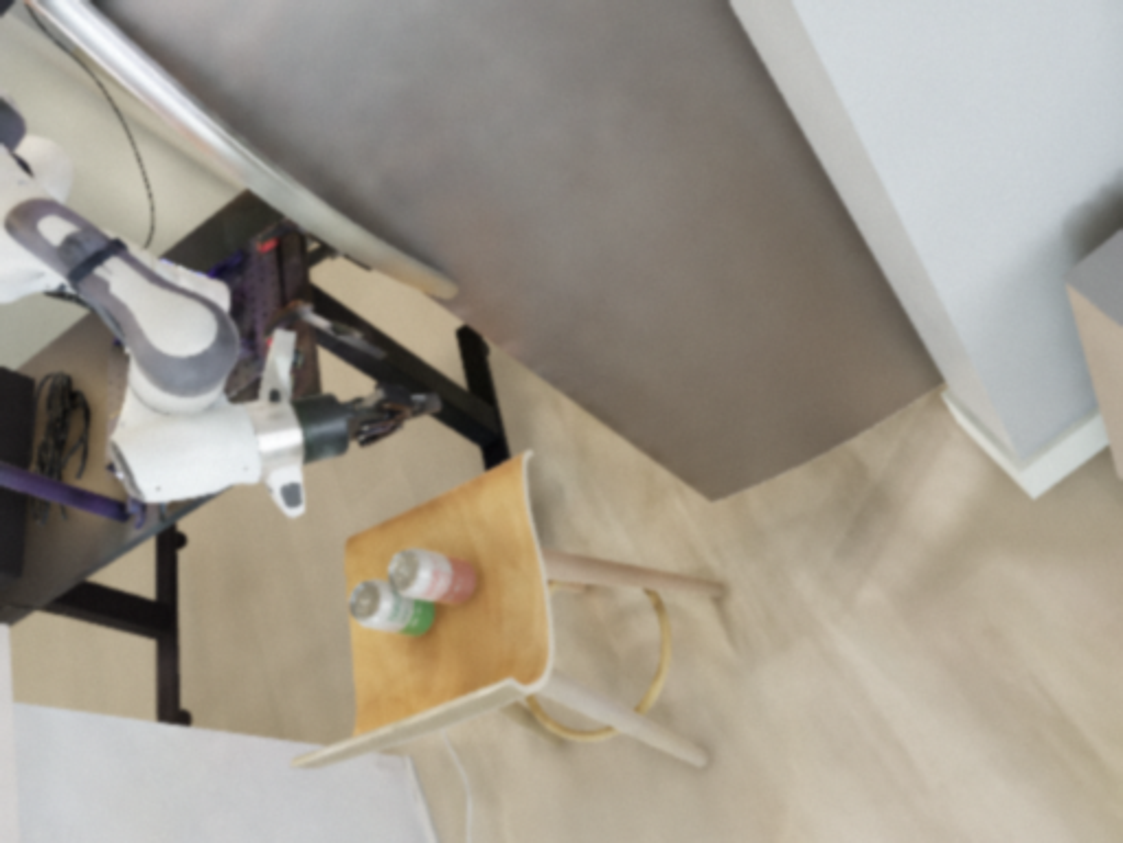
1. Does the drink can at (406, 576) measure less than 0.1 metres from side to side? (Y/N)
Y
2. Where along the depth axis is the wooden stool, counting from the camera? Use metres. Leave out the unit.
1.33
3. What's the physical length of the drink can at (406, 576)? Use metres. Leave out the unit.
0.12
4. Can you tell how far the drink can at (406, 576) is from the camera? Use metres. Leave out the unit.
1.26
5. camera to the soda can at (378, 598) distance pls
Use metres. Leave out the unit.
1.28
